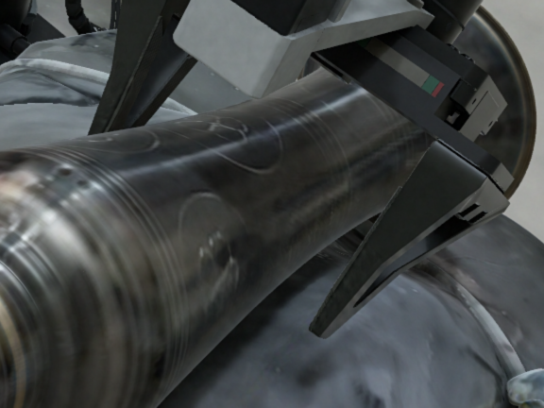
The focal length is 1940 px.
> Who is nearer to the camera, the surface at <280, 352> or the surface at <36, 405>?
surface at <36, 405>
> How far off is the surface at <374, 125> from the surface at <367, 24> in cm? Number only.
12.6
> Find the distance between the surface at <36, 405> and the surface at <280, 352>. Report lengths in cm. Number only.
14.2
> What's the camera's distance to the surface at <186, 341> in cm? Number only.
57.0
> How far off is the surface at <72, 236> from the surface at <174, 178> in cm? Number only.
5.5
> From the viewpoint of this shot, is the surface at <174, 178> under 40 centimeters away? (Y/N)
N.
